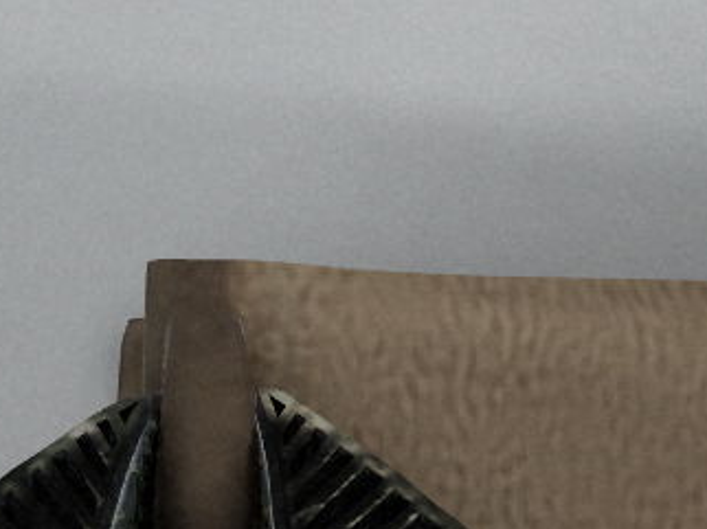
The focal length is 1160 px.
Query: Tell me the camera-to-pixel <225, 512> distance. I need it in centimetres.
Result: 11.5 centimetres
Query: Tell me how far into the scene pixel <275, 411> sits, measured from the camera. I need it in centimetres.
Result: 12.4 centimetres
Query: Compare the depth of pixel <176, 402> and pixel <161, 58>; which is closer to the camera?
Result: pixel <176, 402>
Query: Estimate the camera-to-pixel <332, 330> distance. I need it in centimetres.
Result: 14.1 centimetres
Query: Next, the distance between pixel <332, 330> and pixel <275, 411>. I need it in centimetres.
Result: 2.0 centimetres
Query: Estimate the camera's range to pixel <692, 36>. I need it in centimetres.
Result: 25.8 centimetres
